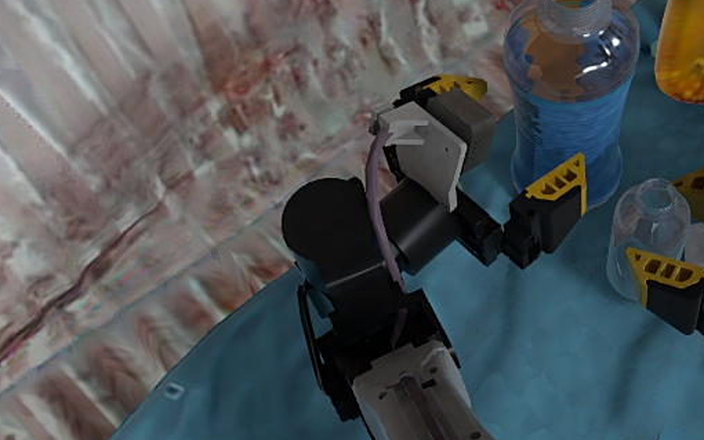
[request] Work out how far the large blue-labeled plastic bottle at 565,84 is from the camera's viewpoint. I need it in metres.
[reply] 0.585
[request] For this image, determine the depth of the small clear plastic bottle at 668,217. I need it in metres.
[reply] 0.611
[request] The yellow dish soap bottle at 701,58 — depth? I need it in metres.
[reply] 0.719
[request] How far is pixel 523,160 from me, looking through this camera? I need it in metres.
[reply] 0.708
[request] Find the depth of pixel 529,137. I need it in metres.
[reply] 0.671
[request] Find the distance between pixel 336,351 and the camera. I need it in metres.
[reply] 0.605
